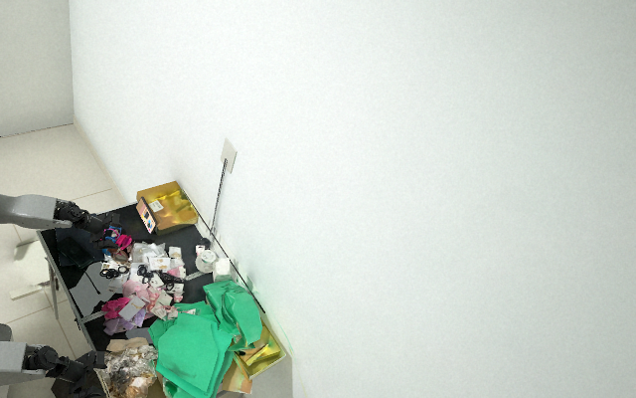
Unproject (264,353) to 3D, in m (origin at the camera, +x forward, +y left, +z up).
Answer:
(1.958, 0.204, -0.594)

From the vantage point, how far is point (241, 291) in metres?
2.03

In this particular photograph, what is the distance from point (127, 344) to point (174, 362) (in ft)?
0.59

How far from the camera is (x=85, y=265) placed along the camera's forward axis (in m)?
1.98

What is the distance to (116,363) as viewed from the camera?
170.7 centimetres

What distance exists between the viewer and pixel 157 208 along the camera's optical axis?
222.1 centimetres

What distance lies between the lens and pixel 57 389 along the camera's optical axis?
232.0 centimetres

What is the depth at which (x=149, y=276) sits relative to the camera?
2.02 metres

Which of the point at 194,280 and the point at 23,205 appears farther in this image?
the point at 194,280

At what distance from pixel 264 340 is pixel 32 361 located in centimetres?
83.1

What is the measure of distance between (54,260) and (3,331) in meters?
0.51

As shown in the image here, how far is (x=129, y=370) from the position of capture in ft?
5.57

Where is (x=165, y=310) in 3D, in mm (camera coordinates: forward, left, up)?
(1962, 588, -431)

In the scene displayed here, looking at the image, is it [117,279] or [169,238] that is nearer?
[117,279]

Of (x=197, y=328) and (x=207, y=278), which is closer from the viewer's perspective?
(x=197, y=328)

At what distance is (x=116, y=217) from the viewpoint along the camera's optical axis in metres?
1.82

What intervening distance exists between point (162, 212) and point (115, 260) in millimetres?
287
